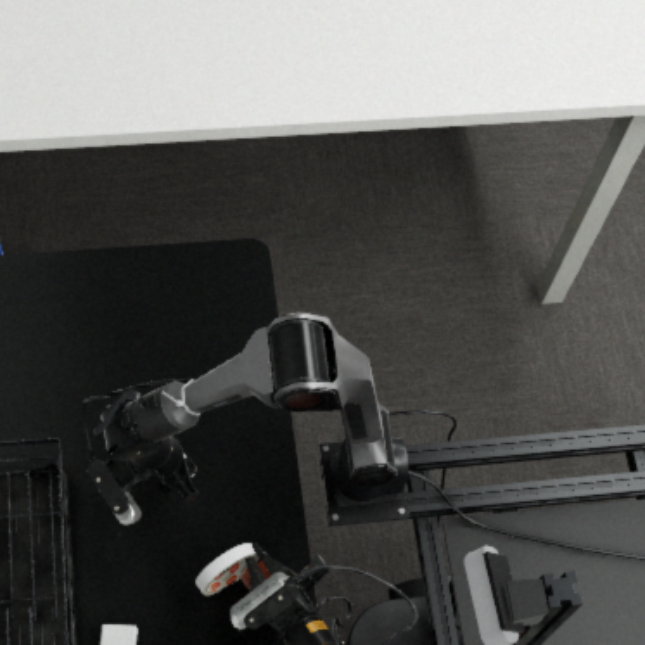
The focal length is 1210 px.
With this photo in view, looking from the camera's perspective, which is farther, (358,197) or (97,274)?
(358,197)

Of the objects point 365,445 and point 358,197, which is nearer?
point 365,445

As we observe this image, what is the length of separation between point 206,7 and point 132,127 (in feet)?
0.91

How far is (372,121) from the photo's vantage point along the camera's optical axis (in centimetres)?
202.7

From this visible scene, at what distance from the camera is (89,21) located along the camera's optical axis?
2.07 metres

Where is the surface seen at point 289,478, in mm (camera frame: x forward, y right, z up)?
(1730, -47, -225)

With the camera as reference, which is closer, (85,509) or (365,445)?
(365,445)

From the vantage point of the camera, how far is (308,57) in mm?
2072

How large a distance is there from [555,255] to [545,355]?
0.744 feet

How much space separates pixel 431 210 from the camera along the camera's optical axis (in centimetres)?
285.4

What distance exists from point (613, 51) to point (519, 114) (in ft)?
0.72

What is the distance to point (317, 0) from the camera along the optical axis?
2.13 metres

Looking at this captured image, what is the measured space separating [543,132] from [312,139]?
56.6 centimetres

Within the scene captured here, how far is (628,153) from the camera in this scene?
2.27 meters

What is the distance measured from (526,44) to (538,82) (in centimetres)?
8.2

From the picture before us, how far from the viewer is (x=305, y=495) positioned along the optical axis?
2.49m

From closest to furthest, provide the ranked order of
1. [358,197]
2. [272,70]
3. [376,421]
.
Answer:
[376,421], [272,70], [358,197]

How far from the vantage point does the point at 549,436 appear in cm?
175.9

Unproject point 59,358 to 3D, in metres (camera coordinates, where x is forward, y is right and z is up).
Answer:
(1.793, -0.390, -0.055)

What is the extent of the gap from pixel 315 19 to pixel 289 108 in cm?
19.3

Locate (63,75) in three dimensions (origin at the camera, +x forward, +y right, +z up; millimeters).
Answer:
(2016, -424, 402)

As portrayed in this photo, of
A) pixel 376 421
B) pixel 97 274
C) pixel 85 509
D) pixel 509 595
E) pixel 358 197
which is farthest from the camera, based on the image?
pixel 358 197

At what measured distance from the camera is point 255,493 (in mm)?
1715
